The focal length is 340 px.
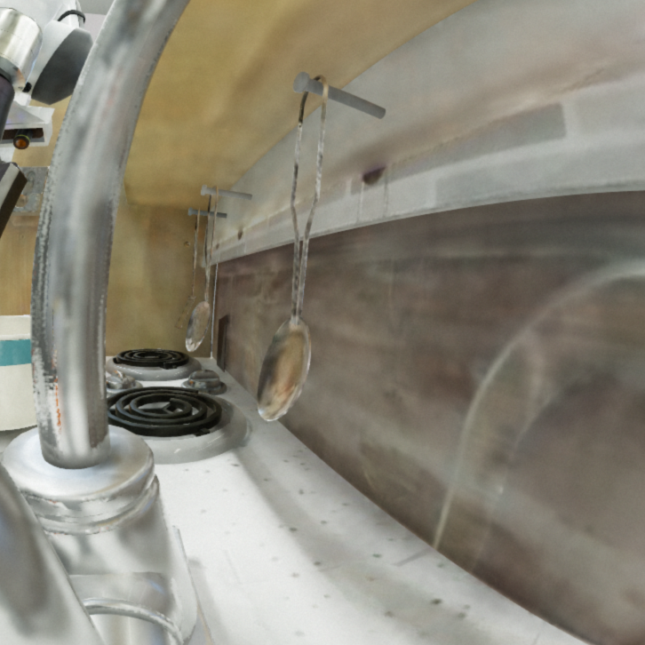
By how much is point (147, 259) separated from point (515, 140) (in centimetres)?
50.9

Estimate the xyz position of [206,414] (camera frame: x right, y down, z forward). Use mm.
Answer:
(-89, 70, 244)

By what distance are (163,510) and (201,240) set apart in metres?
0.504

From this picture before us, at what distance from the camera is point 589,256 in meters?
0.083

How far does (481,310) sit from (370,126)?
0.101 m

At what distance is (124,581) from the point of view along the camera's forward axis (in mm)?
43

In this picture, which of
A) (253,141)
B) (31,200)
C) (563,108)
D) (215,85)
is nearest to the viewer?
(563,108)

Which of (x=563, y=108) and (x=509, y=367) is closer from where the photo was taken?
(x=563, y=108)

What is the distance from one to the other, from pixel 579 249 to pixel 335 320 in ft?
0.490

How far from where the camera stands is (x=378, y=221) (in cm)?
14.4

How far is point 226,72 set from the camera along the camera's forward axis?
15.2 cm

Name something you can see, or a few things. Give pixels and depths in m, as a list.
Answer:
- faucet (103,148): 0.046 m
- hob knob (200,382): 0.342 m
- hanging utensil (196,338): 0.290 m

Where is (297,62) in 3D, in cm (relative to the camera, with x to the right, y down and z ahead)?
(-1.4, -13.8, 14.4)

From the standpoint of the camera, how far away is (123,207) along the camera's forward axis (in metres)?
0.440

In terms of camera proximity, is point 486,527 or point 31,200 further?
point 31,200

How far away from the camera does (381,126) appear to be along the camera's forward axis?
0.137 metres

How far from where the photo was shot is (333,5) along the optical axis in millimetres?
99

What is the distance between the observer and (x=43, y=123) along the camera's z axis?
20.2cm
